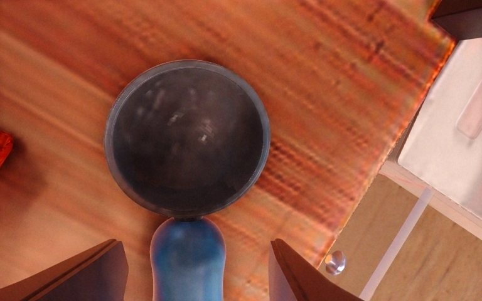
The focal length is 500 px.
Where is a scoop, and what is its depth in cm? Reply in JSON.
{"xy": [185, 118], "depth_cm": 12.6}
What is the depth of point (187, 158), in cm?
12.7
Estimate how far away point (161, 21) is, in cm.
12.4
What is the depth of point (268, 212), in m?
0.137
